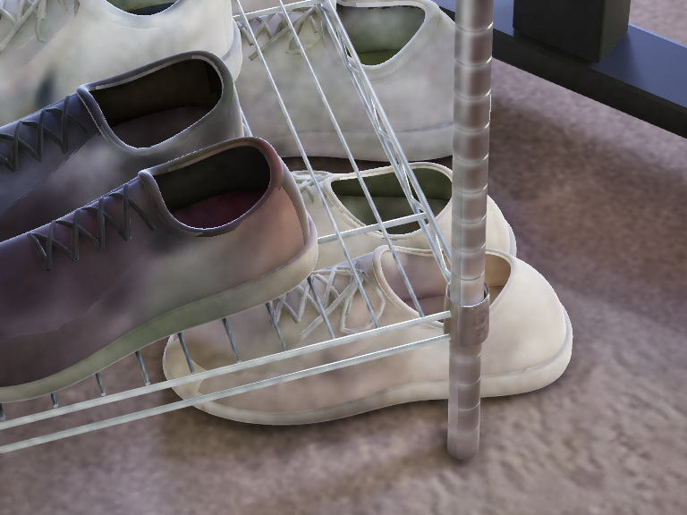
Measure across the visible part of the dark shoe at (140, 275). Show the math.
Actual span: about 9.8 cm
Opposite edges: (106, 194), (167, 336)
Span in the image = sqrt((167 - 106)^2 + (336 - 194)^2) = 155 px
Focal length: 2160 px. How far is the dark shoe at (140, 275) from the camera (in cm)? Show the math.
Depth = focal length * actual span / span in the image = 2160 * 9.8 / 155 = 136.6 cm
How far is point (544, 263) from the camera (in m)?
1.614
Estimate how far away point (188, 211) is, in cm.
139.5
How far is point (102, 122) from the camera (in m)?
1.373
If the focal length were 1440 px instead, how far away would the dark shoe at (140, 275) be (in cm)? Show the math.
Depth = focal length * actual span / span in the image = 1440 * 9.8 / 155 = 91.0 cm
